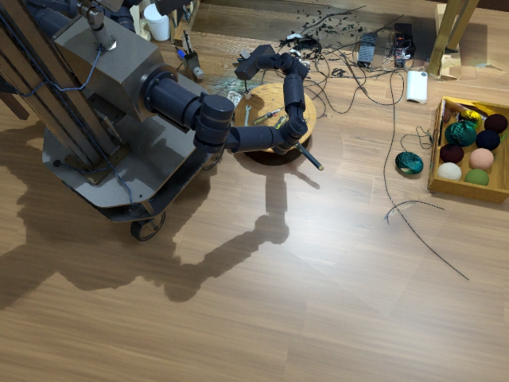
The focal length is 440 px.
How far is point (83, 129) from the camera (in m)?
1.39
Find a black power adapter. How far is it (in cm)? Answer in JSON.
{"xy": [367, 52], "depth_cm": 217.4}
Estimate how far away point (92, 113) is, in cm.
134.5
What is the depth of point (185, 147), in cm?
157.8
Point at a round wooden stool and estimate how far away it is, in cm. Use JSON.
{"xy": [263, 104], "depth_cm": 195.1}
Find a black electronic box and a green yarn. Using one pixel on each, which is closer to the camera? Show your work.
Black electronic box: at (399, 39), depth: about 220.4 cm
Green yarn: at (463, 130), depth: about 188.2 cm
Depths: 188.2 < 220.4
Closer: green yarn
